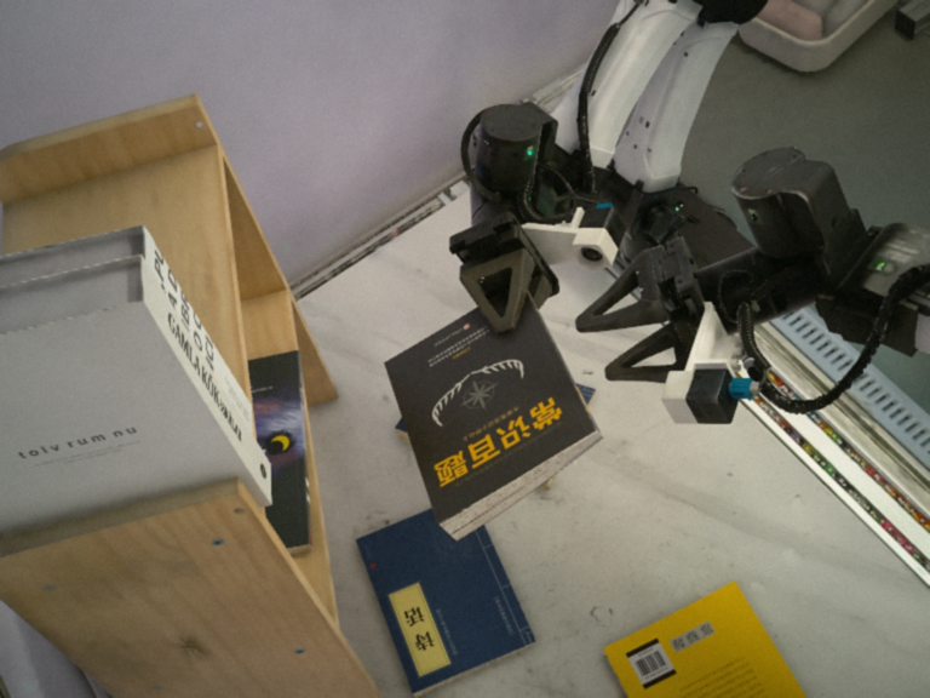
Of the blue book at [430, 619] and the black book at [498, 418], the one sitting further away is the blue book.
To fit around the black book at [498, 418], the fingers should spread 0.15 m.
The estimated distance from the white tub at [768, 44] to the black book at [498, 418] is 0.80 m.
